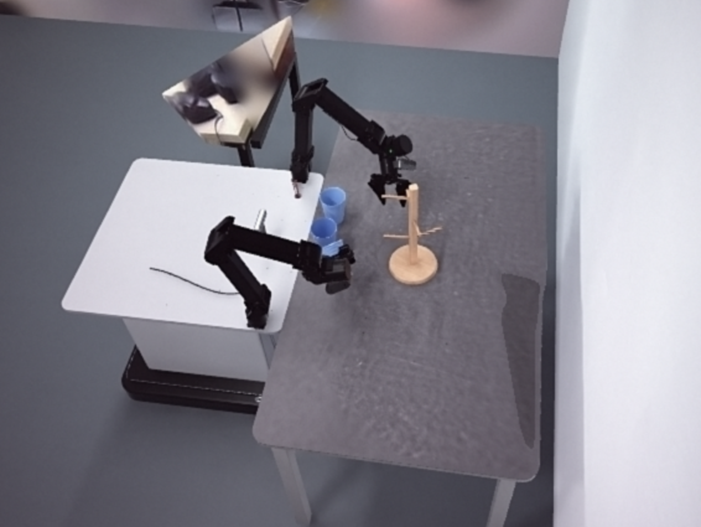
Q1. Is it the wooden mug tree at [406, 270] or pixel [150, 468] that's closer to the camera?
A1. wooden mug tree at [406, 270]

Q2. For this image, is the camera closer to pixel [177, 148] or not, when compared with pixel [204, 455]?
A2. no

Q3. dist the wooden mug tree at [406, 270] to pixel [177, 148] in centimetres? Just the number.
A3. 201

